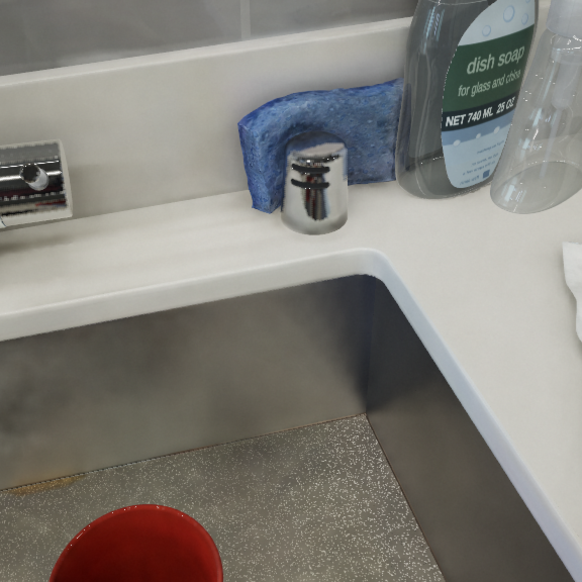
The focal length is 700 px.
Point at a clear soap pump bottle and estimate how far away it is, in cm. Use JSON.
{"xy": [560, 121], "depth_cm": 41.8}
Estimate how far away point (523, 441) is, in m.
0.320
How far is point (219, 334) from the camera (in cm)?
46.3
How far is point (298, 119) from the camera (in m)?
0.446
